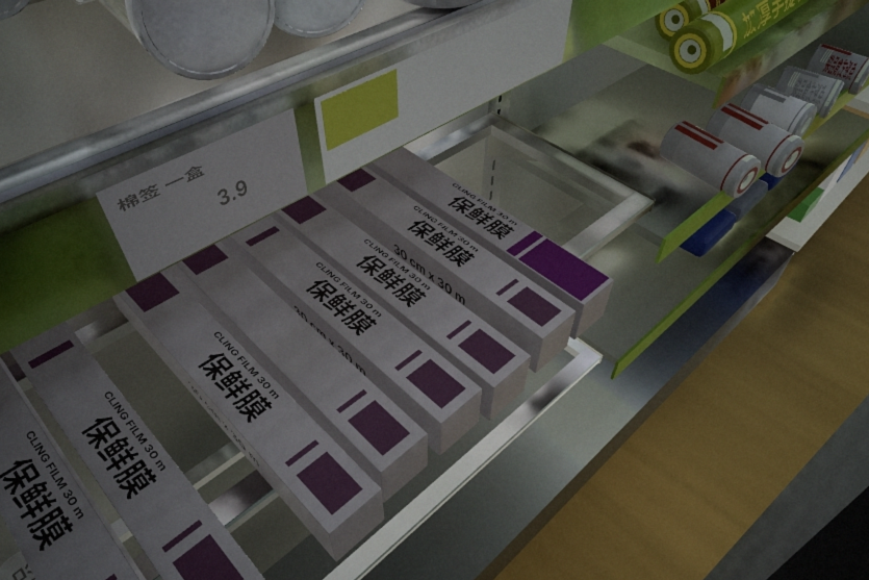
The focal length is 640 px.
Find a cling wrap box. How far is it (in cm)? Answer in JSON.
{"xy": [120, 459], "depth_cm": 40.4}
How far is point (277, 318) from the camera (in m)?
0.487
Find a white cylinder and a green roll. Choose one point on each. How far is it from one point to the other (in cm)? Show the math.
White cylinder: pixel (738, 170), depth ≈ 73.5 cm
Green roll: pixel (717, 38), depth ≈ 55.1 cm
Offset across the image ≈ 12.9 cm
Depth offset = 73.5 - 55.1 = 18.4 cm
Straight-line distance = √(offset across the image² + depth offset²) = √(12.9² + 18.4²) = 22.5 cm
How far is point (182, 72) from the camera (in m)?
0.265
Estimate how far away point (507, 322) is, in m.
0.501
